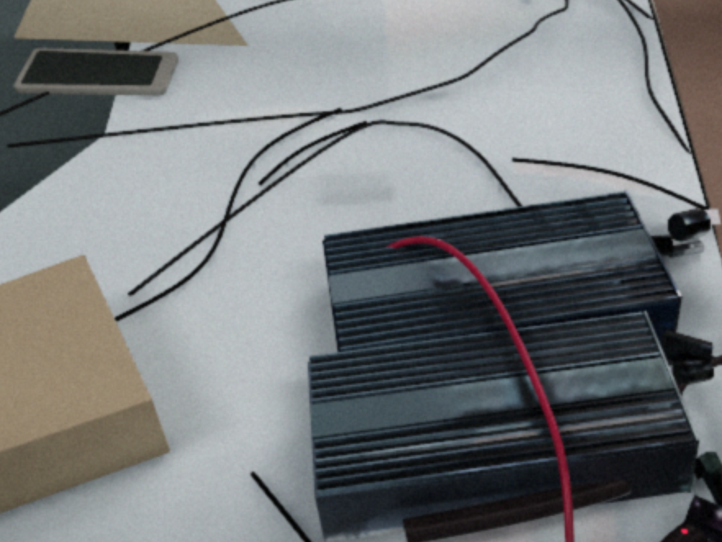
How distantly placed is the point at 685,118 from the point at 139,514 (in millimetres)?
589

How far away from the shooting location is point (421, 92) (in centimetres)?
100.2

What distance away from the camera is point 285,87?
104.6 centimetres

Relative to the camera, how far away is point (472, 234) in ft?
2.533

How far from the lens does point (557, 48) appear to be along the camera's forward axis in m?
1.049

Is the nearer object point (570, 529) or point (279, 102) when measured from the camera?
point (570, 529)

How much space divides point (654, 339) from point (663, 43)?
476 millimetres

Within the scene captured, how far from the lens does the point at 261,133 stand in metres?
0.989

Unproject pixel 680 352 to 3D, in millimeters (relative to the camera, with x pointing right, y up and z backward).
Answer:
(215, -55, -696)

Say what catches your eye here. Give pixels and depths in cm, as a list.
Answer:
- carton (10,434): 66.8 cm

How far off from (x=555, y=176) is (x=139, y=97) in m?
0.432

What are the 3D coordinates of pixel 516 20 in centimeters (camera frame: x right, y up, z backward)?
(16.5, 26.6, -109.9)

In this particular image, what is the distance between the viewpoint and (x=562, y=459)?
60.9 centimetres

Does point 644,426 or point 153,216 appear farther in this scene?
point 153,216

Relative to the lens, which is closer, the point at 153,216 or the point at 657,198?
the point at 657,198

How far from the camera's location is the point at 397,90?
1020 mm

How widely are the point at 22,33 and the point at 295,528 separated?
758 millimetres

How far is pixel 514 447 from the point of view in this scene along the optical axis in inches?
24.60
